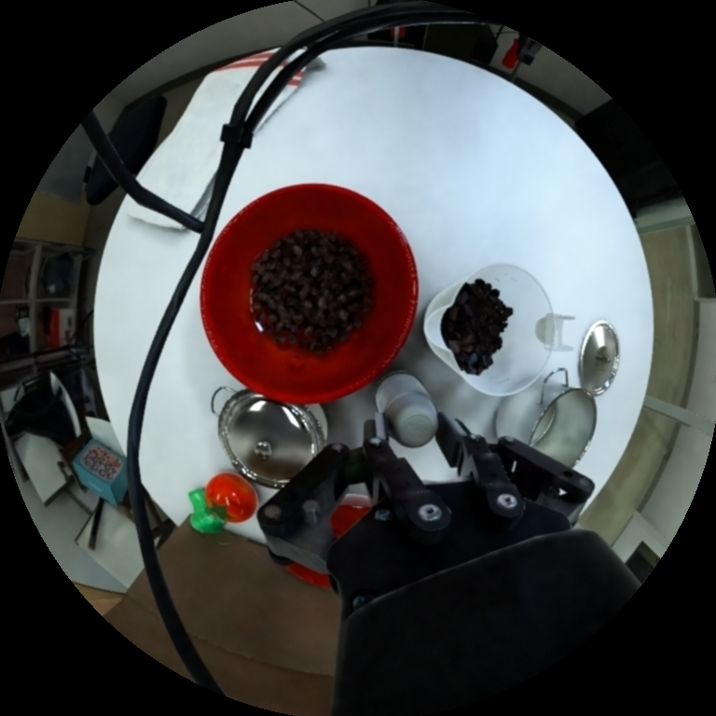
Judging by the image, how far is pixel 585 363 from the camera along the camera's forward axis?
0.711ft

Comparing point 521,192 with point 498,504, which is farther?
point 521,192

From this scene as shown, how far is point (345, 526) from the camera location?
0.250 meters

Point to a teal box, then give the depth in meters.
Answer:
(105, 474), 0.549 meters

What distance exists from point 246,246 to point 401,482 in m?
0.200

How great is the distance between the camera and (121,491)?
60.8cm

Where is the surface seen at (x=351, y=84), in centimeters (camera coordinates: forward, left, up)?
(17.3, 0.9, 33.4)

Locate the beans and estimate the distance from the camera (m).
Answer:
(311,243), 0.195 m

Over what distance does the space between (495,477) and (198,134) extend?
1.371ft

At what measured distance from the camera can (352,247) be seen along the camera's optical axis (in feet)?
0.626

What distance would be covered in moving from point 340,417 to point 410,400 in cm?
10.0

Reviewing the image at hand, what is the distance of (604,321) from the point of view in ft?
0.674

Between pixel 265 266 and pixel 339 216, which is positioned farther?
pixel 265 266

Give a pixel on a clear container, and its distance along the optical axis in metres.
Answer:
(536, 339), 0.150 metres

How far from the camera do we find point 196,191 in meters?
0.185

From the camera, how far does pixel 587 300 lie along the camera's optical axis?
20.7 cm

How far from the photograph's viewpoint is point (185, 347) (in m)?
0.227

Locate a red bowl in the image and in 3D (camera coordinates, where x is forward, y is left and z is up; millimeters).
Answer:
(290, 213), at (172, 54, 116)

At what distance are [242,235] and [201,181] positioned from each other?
0.120 m

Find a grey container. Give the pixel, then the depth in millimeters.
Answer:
[408, 406], 146 millimeters

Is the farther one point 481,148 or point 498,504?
point 481,148

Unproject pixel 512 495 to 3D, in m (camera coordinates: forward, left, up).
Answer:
(0.061, -0.050, -0.044)
